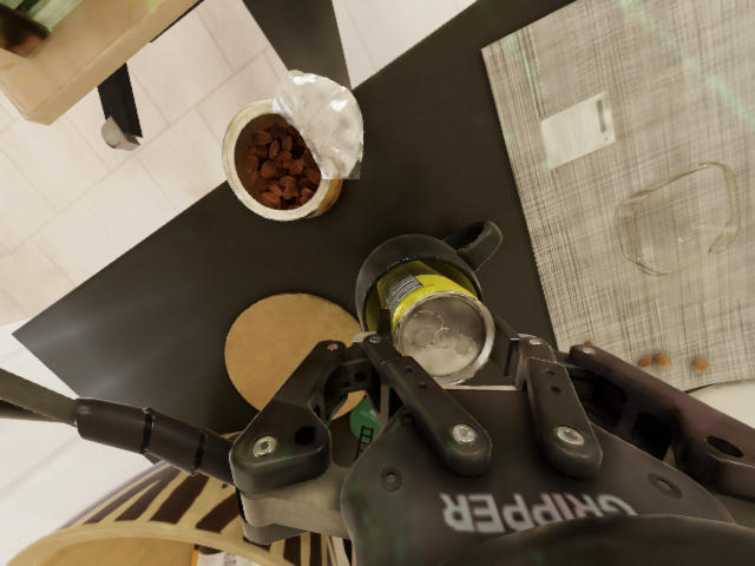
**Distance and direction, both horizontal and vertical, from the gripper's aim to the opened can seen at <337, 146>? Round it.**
7cm to the left and 11cm up should do it.

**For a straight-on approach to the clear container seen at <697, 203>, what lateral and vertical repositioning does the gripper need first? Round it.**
Needs 27cm to the right and 8cm up to point at the clear container.

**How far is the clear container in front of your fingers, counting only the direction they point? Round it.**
The clear container is 11cm ahead.

